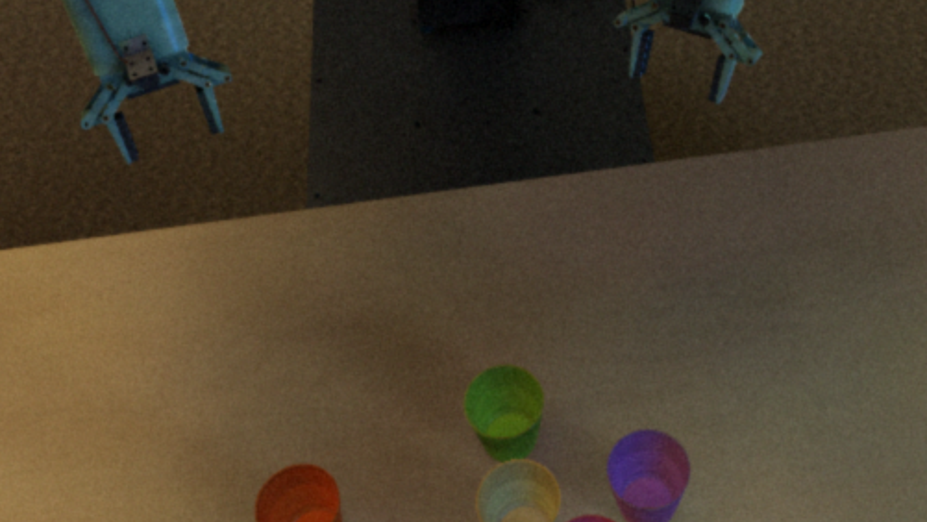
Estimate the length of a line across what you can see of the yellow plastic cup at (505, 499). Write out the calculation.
Real size ~ 7.8 cm
Endpoints: (475, 499), (560, 499)
Apparent size = 560 - 475 = 85 px
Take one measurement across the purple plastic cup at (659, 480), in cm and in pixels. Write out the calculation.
Real size ~ 7.5 cm
Endpoints: (608, 480), (688, 480)
Apparent size = 688 - 608 = 80 px
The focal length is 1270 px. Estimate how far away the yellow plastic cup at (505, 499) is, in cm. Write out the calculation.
Depth = focal length * real size / apparent size = 1270 * 7.8 / 85 = 116.5 cm
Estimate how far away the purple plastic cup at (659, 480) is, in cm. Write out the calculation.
Depth = focal length * real size / apparent size = 1270 * 7.5 / 80 = 119.1 cm
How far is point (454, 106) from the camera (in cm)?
202.5
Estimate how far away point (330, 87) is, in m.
2.06
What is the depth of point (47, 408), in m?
1.32
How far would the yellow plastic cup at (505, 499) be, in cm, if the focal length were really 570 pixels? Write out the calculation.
Depth = focal length * real size / apparent size = 570 * 7.8 / 85 = 52.3 cm
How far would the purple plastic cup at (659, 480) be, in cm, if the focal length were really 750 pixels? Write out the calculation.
Depth = focal length * real size / apparent size = 750 * 7.5 / 80 = 70.3 cm
